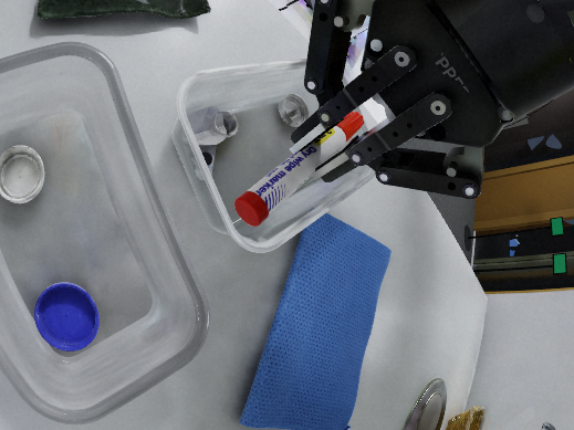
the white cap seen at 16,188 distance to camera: 0.121 m
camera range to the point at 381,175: 0.155 m
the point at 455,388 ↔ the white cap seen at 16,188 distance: 0.803 m
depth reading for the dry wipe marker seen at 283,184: 0.166 m
